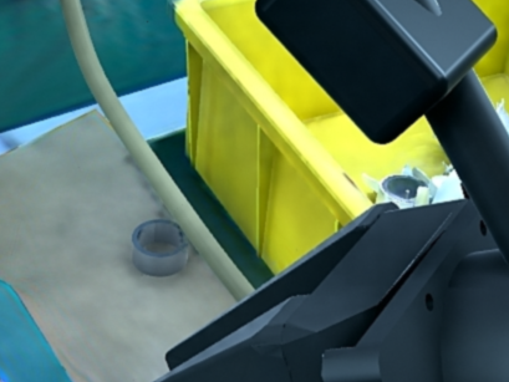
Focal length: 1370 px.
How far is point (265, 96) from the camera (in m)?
0.543
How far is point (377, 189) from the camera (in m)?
0.615
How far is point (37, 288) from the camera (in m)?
0.560
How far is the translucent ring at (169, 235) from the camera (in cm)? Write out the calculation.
True size ≈ 2.3 cm
Edge pixels: (131, 248), (187, 248)
Size in the image = 187 - 131 = 56 px
Distance from the camera = focal length · true size / size in the image = 1370 · 2.3 / 56 = 56.3 cm
